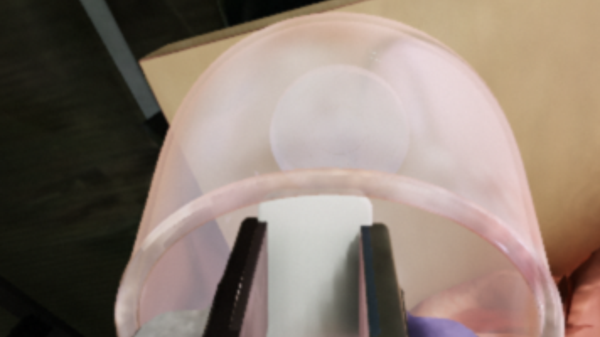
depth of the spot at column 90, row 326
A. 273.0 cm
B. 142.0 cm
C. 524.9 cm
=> B.
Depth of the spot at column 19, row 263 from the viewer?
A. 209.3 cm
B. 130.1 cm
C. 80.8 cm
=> B.
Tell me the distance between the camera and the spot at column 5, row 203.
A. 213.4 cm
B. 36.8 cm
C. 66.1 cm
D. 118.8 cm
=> D.
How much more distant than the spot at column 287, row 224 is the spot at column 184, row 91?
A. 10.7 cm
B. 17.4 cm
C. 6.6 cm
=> C.
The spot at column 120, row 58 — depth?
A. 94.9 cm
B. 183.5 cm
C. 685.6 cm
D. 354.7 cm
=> A.
